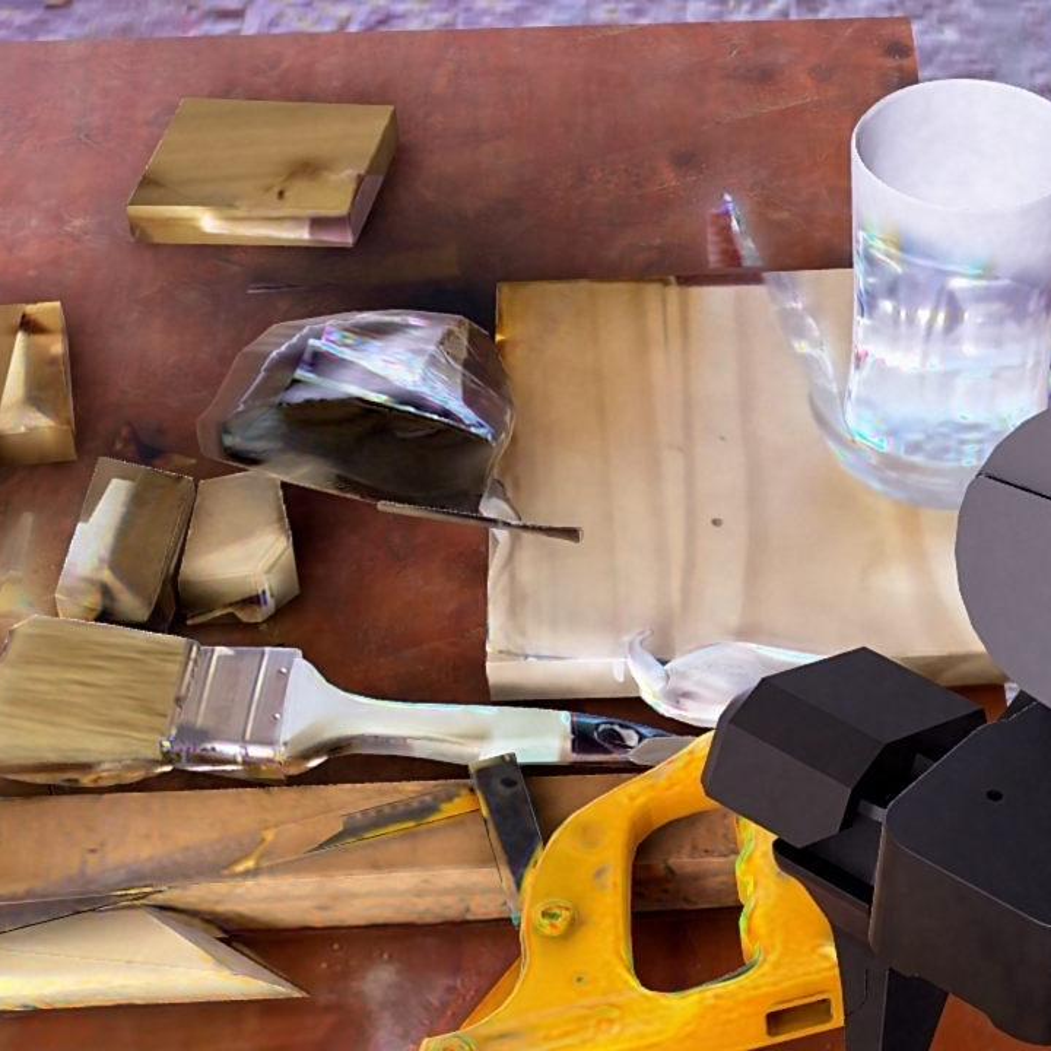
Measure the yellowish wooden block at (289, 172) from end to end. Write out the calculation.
Actual size ≈ 9.7 cm
Edges: (144, 170), (385, 174)
Apparent size = √((385 - 144)² + (174 - 170)²) = 241 px
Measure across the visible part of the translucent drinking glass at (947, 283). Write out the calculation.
Actual size ≈ 14.1 cm
Edges: (916, 483), (980, 80)
Apparent size = √((980 - 916)² + (483 - 80)²) = 408 px
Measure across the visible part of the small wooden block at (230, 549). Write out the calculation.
Actual size ≈ 3.8 cm
Edges: (182, 556), (291, 541)
Apparent size = √((291 - 182)² + (556 - 541)²) = 110 px
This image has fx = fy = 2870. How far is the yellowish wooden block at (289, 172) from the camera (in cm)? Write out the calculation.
Distance from the camera = focal length × actual size / apparent size = 2870 × 9.7 / 241 = 115.5 cm
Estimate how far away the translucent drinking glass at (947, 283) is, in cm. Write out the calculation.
Distance from the camera = focal length × actual size / apparent size = 2870 × 14.1 / 408 = 99.2 cm
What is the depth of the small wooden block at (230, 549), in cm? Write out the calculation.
Distance from the camera = focal length × actual size / apparent size = 2870 × 3.8 / 110 = 99.1 cm
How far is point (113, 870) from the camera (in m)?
0.876
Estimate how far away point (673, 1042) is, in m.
0.802
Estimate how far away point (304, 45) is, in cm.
126.9
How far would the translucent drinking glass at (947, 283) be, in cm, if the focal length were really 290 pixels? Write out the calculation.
Distance from the camera = focal length × actual size / apparent size = 290 × 14.1 / 408 = 10.0 cm
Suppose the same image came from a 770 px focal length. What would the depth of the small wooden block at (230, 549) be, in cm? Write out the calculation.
Distance from the camera = focal length × actual size / apparent size = 770 × 3.8 / 110 = 26.6 cm
